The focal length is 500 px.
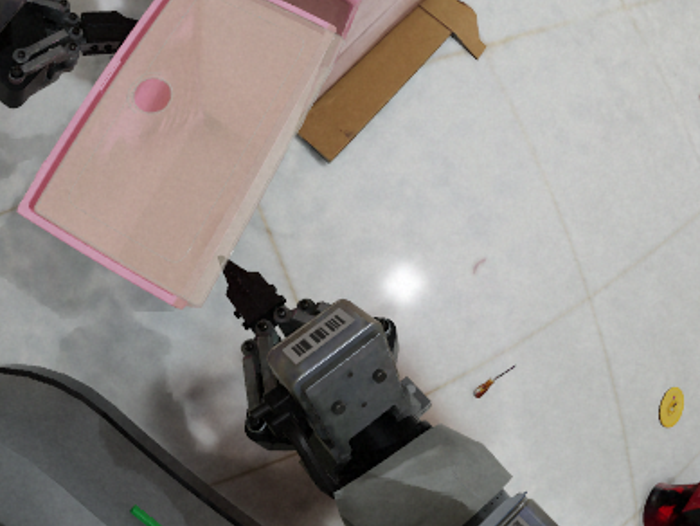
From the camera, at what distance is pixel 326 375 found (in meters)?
0.178

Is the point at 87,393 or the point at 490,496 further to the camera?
the point at 87,393

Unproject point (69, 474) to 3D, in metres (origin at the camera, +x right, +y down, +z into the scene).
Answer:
(-0.183, 0.153, 0.288)

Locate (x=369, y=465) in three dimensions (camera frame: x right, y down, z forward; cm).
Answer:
(1.2, 8.9, 21.2)

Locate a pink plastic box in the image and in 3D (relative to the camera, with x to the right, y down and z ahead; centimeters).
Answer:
[251,65], at (-5.7, -12.0, 28.4)

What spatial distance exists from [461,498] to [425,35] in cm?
61.6

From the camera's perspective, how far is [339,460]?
20.6cm

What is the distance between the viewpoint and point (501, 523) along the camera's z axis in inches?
5.29

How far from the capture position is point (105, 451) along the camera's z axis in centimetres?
35.5

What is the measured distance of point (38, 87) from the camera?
261 millimetres

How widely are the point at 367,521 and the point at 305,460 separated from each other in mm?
36

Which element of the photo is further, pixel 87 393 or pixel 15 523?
pixel 87 393

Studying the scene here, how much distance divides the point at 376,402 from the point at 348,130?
0.449m

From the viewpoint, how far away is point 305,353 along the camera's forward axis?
7.26 inches

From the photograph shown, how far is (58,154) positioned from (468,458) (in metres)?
0.269

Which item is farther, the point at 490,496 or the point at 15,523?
the point at 15,523

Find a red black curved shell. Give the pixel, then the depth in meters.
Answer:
(679,517), 0.619 meters

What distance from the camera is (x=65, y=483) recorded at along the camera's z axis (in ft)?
0.914

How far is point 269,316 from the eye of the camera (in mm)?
281
